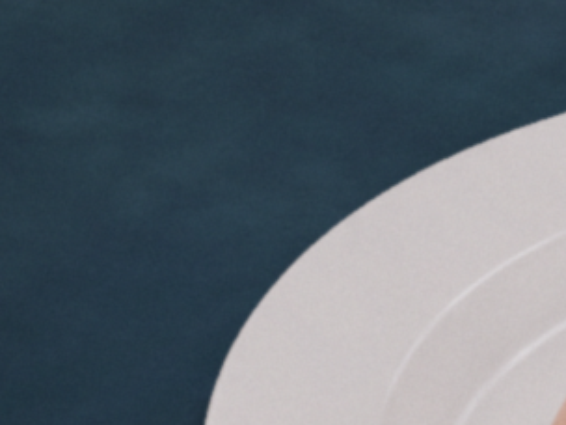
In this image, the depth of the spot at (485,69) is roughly 728 millimeters.
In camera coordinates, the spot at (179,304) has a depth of 670 millimeters.
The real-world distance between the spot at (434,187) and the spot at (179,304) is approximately 47 millimeters.
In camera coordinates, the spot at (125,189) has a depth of 704 millimeters.
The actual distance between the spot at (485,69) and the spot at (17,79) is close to 84 millimeters.
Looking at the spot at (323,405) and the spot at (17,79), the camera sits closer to the spot at (323,405).
